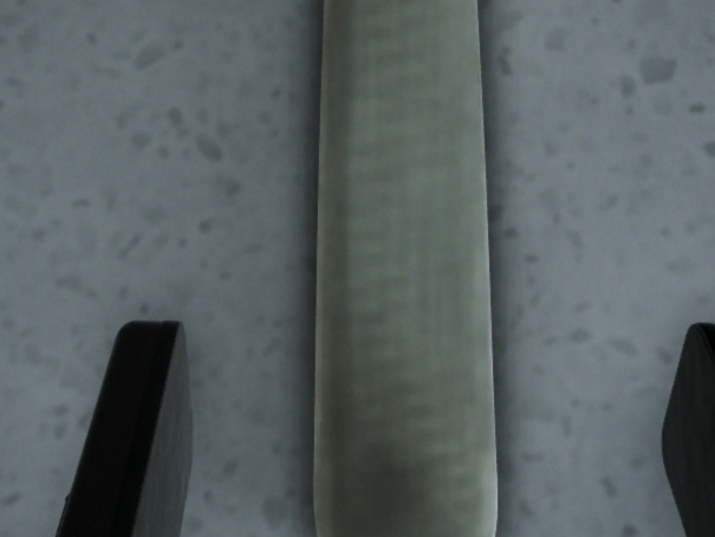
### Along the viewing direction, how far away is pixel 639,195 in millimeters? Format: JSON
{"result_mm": 143}

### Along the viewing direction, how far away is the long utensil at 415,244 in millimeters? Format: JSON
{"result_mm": 129}

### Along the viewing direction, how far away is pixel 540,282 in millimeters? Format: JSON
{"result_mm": 143}

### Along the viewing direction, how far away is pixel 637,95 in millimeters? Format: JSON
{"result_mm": 142}

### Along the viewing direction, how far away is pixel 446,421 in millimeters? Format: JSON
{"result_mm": 130}

